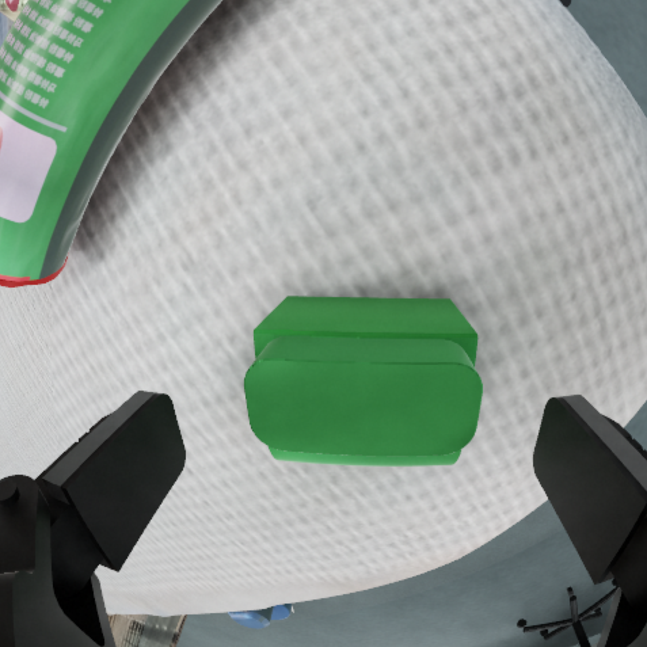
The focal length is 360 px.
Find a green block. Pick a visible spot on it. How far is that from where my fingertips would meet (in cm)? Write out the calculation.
Where the fingertips would meet: pixel (355, 426), depth ~ 7.8 cm
Green block: pixel (427, 383), depth ~ 7.8 cm
Ahead = object depth - fingertip depth = 7.8 - 7.8 = 0.0 cm
Right of the fingertips ~ 1.6 cm
Down from the fingertips ~ -1.0 cm
Distance = sqrt(ahead**2 + right**2 + down**2) = sqrt(0.0**2 + 1.6**2 + (-1.0)**2) = 1.9 cm
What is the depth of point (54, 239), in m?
0.095
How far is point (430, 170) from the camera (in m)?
0.119
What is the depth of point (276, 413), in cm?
8.1
